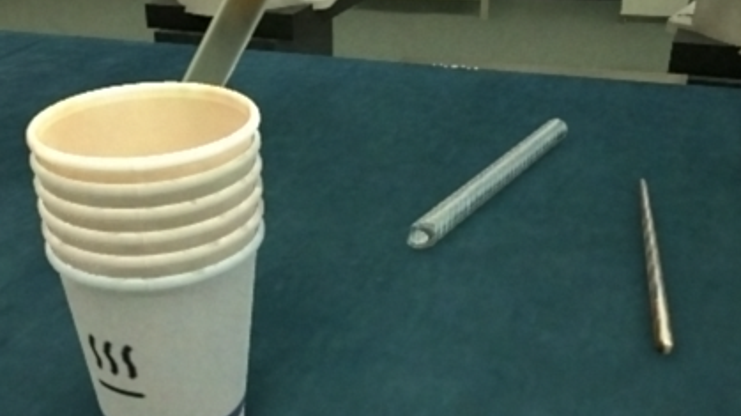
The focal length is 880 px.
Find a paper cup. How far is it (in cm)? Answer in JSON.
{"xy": [177, 130], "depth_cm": 32.1}
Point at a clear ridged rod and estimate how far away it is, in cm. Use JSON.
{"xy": [418, 231], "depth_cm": 46.0}
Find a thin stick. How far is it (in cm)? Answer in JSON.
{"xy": [667, 344], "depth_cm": 36.1}
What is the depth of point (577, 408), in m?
0.34
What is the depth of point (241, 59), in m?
0.79
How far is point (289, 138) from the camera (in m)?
0.61
